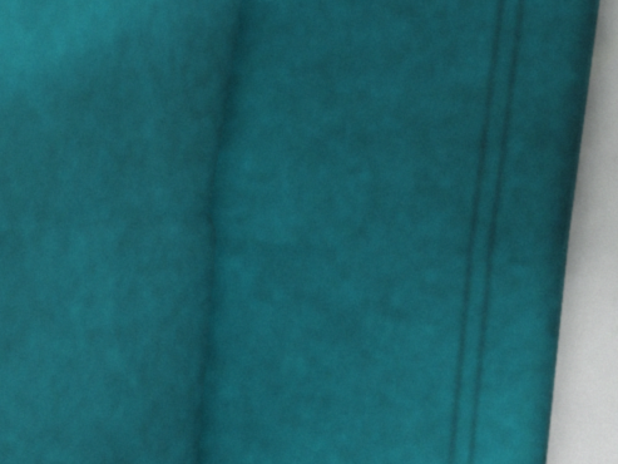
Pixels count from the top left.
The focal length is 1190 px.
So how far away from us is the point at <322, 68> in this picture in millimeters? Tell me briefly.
The depth at the point at <322, 68> is 224 mm.

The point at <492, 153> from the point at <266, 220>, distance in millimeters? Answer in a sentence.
The 3D distance between the point at <492, 153> and the point at <266, 220> comes to 44 mm.

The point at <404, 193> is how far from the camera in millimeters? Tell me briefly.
The point at <404, 193> is at a depth of 224 mm.

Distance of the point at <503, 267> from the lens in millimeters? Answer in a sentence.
Measured from the camera, the point at <503, 267> is 224 mm away.

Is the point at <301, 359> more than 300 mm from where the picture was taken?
No

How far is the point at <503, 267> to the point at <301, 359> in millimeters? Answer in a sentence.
The straight-line distance between the point at <503, 267> and the point at <301, 359> is 42 mm.

